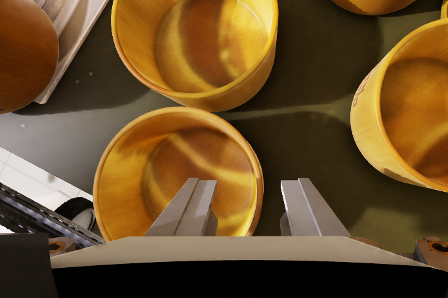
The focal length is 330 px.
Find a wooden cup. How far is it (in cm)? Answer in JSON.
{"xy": [227, 2], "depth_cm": 21.4}
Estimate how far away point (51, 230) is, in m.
0.648
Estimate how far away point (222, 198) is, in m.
0.202
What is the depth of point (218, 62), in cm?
21.1
